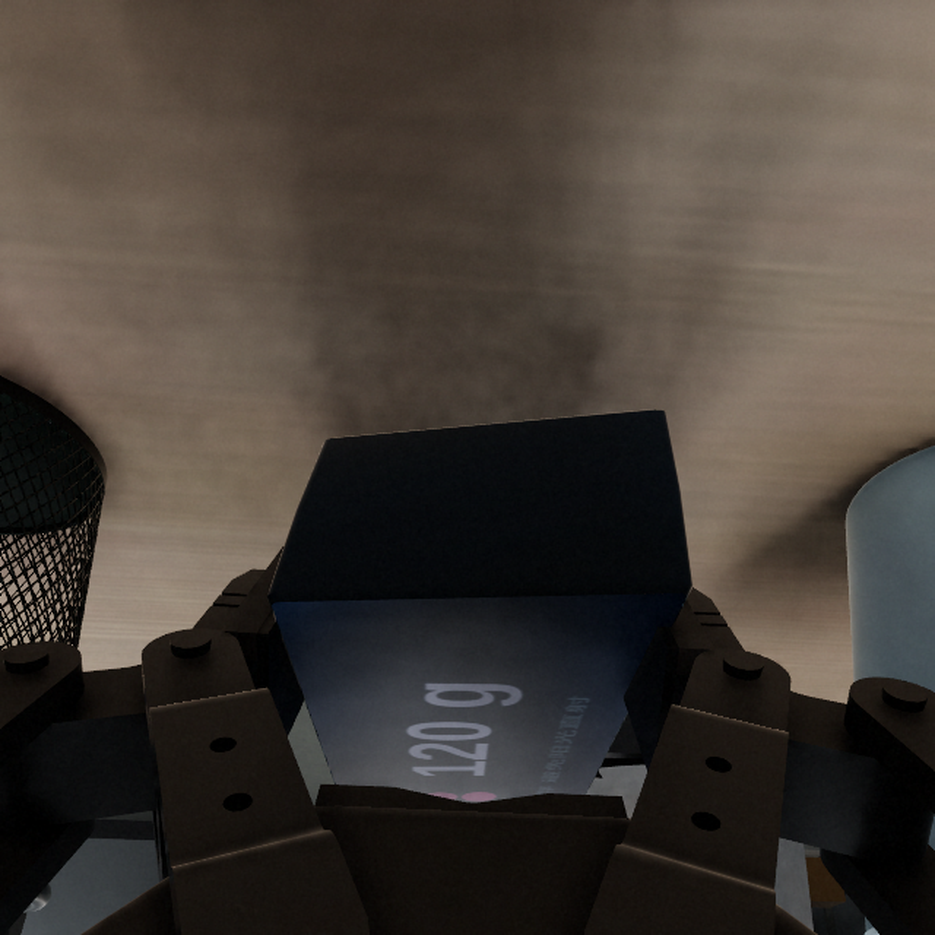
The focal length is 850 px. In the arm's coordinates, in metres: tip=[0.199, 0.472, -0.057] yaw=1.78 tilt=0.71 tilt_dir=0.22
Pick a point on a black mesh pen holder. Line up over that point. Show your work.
Black mesh pen holder: at (63, 468)
Going straight down, the gripper lands at: (472, 529)
Error right in the picture ~ -0.103 m
Error up in the picture ~ -0.044 m (as if seen from straight overhead; perspective puts the point's pixel above the landing spot)
Picture right, in the arm's axes = (cos(yaw), sin(yaw)) = (cos(1.78), sin(1.78)) = (-0.208, 0.978)
Picture up, in the arm's axes = (-sin(yaw), cos(yaw)) = (-0.978, -0.208)
Move = error right * picture right + error up * picture up = -0.103 * (-0.208, 0.978) + (-0.044) * (-0.978, -0.208) = (0.064, -0.092) m
Goal = tip + move = (0.199, 0.472) + (0.064, -0.092) = (0.263, 0.380) m
Length of the move = sqrt(0.064**2 + (-0.092)**2) = 0.112 m
Lined up to begin with (within 0.02 m)? 0.112 >= 0.02, so no
